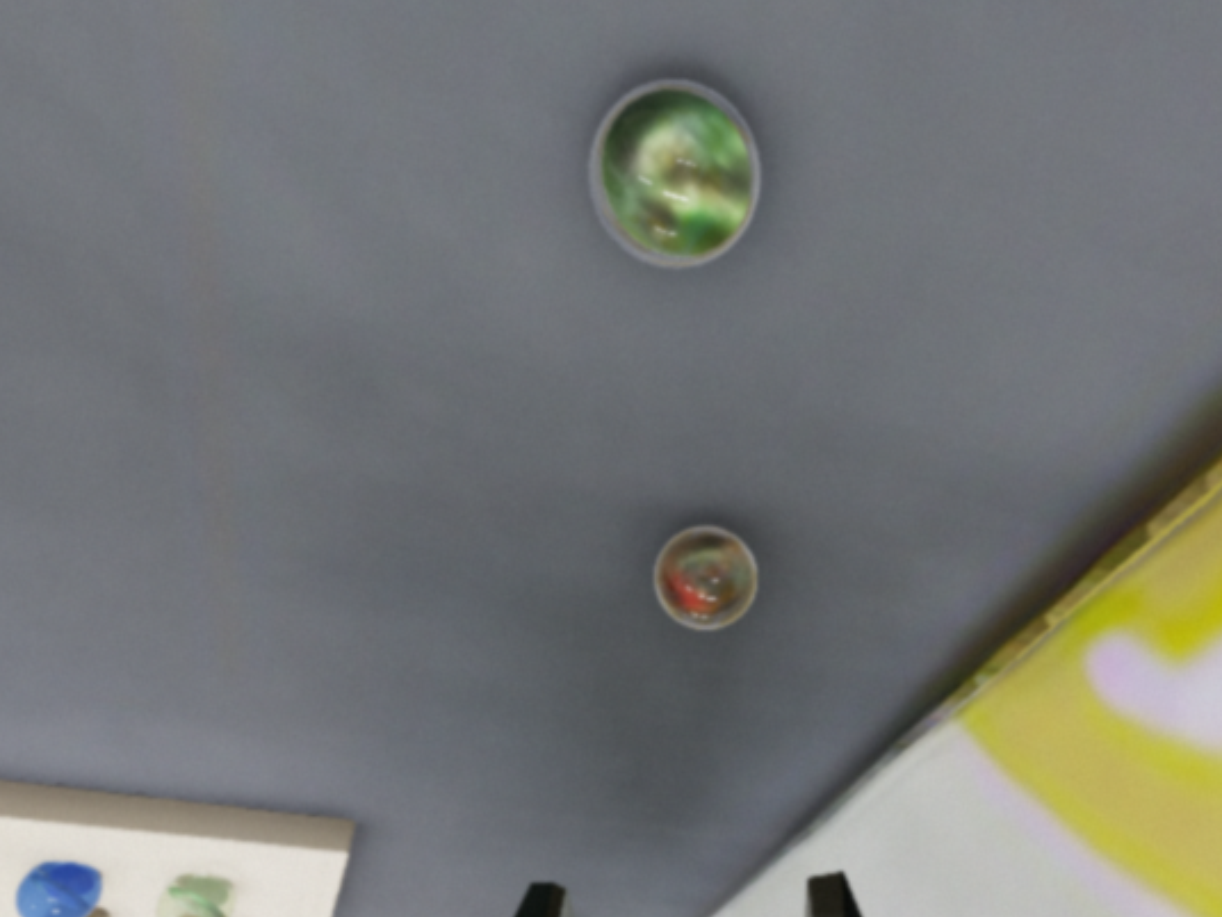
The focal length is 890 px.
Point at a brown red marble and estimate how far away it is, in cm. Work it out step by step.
Position in the image: (703, 582)
Edge pixels: (654, 578), (756, 578)
Apparent span = 756 - 654 = 102 px
Physical span ≈ 1.3 cm
Distance = focal length · physical span / apparent span = 890 · 1.3 / 102 = 11.3 cm
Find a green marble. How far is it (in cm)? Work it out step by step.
Position in the image: (687, 142)
Edge pixels: (588, 174), (758, 174)
Apparent span = 758 - 588 = 170 px
Physical span ≈ 1.4 cm
Distance = focal length · physical span / apparent span = 890 · 1.4 / 170 = 7.3 cm
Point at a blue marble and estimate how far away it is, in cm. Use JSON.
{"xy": [51, 883], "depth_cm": 17.0}
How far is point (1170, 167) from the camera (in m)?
0.084
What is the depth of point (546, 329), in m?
0.094
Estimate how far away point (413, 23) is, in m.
0.071
